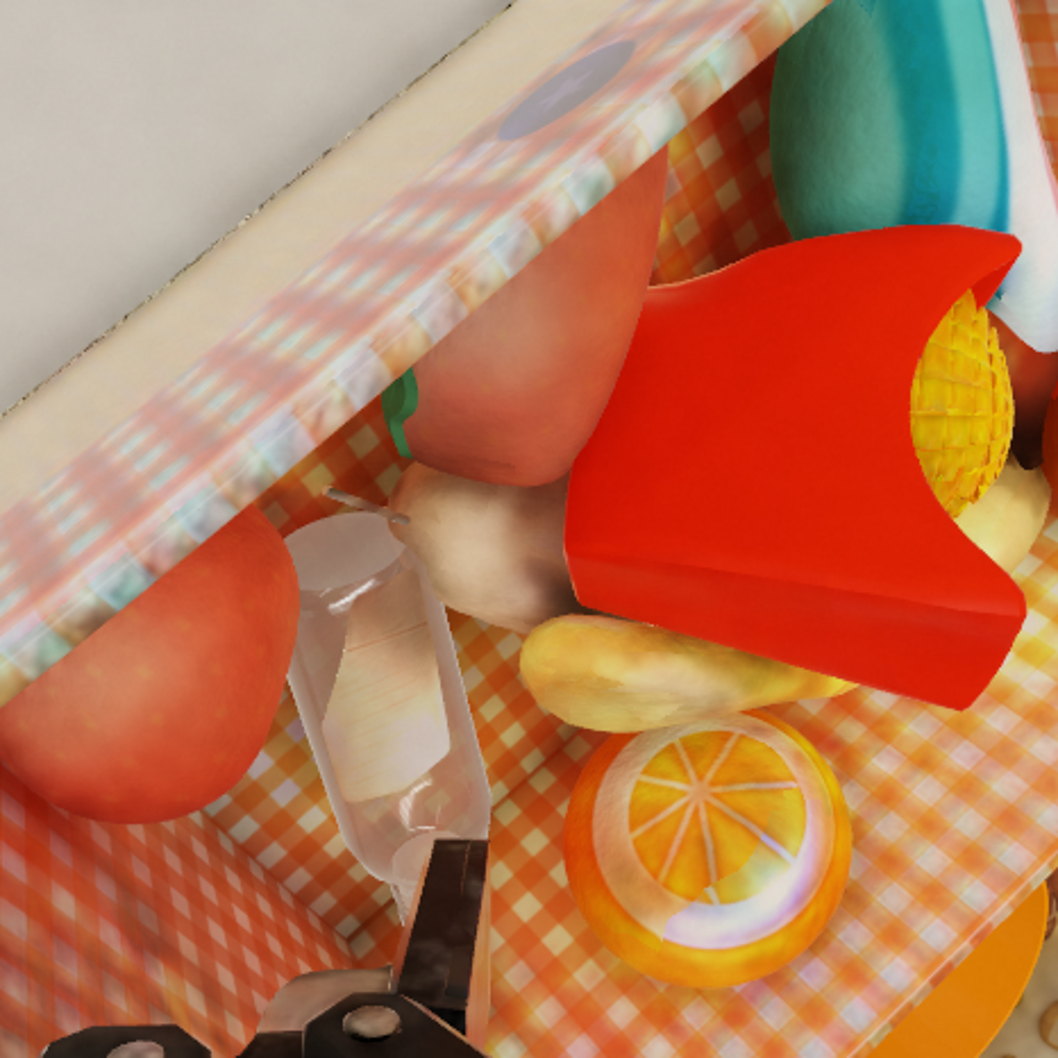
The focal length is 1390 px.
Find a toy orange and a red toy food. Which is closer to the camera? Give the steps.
Toy orange: pixel (691, 875), depth ≈ 24.6 cm
Red toy food: pixel (720, 393), depth ≈ 22.3 cm
Comparison: 22.3 < 24.6
Answer: red toy food
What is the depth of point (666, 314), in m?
0.232
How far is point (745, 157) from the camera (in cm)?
27.1
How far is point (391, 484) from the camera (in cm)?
26.2
